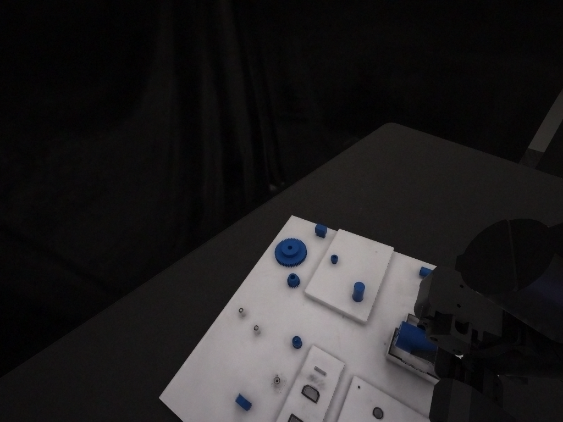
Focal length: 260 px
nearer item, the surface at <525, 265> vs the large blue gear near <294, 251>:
the surface at <525, 265>
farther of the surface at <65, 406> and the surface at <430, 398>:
the surface at <65, 406>
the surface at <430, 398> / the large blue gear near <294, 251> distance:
27.7 cm
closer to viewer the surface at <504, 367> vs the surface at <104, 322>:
the surface at <504, 367>
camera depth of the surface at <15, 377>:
41.7 cm
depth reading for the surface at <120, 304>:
48.4 cm
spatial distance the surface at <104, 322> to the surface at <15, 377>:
14.1 cm
